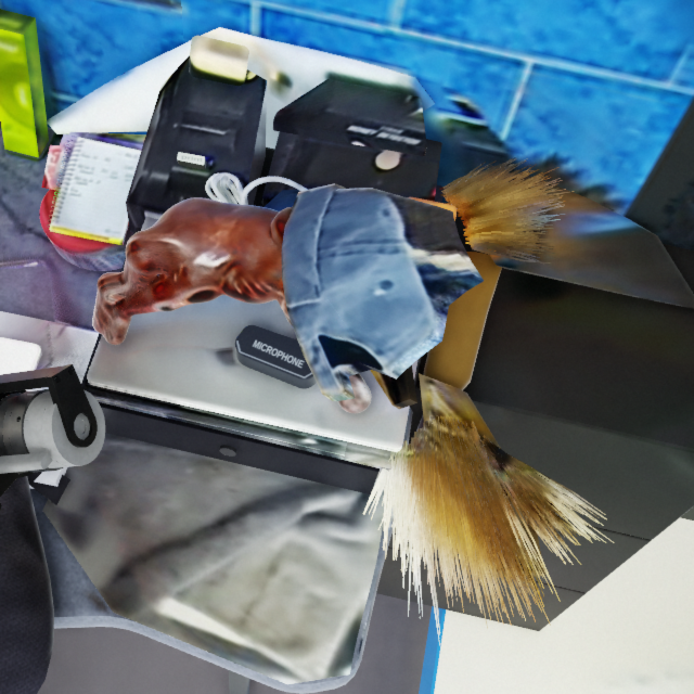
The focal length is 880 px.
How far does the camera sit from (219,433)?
2.902ft

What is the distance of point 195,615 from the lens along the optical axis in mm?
861

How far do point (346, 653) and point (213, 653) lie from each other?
0.423 feet

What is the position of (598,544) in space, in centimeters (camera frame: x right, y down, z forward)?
(35.2, 27.8, 123.7)

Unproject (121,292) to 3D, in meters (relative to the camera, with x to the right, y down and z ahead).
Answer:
(-0.211, -0.051, 0.827)

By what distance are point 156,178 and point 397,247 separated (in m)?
0.366

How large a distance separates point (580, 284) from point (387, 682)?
100.2 centimetres

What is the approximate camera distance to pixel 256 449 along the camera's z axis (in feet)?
2.940

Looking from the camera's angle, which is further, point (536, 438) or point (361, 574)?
point (536, 438)

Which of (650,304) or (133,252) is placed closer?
(133,252)

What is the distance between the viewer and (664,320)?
1.054 meters

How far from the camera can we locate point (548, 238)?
1.034 m

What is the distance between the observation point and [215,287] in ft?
2.606

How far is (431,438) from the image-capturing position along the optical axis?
2.916ft

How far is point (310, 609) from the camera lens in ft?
2.869

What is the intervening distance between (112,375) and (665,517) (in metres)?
0.708
